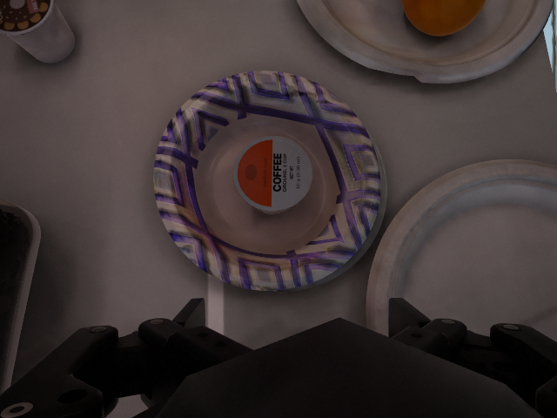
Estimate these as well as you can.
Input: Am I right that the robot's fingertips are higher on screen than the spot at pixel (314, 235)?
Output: No.
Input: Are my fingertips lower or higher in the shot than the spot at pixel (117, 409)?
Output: In the shot, the fingertips appear higher than the spot at pixel (117, 409).
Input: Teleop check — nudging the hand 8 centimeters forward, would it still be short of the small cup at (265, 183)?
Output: no
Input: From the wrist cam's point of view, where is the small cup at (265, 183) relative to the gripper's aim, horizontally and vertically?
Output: Move 1.7 centimeters to the left and 6.7 centimeters up.
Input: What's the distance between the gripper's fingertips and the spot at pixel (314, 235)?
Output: The spot at pixel (314, 235) is 8.7 centimeters away.
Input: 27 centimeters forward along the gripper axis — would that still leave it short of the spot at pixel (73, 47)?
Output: no
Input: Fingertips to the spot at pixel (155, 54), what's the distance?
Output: Looks like 23.7 centimeters.
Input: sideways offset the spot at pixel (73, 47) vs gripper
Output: Maybe 17.3 centimeters to the left.
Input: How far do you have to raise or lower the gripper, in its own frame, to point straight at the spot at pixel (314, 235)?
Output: For the arm to point straight at the spot at pixel (314, 235), its up/down shift in the gripper's own frame is 3.1 centimeters up.
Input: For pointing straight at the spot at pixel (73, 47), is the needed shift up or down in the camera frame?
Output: It's up.
